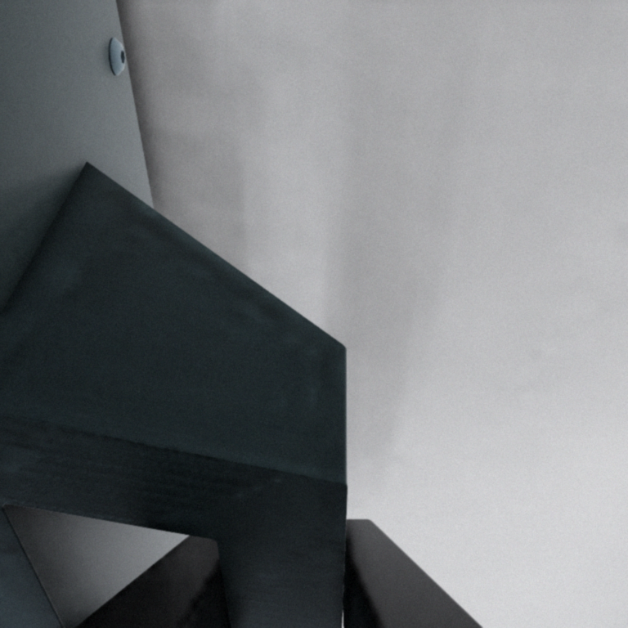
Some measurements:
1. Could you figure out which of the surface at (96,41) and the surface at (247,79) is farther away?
The surface at (247,79).
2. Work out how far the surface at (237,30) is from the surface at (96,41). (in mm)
Roughly 31 mm.
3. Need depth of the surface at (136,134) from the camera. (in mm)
Roughly 126 mm.
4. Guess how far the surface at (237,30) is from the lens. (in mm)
Roughly 128 mm.
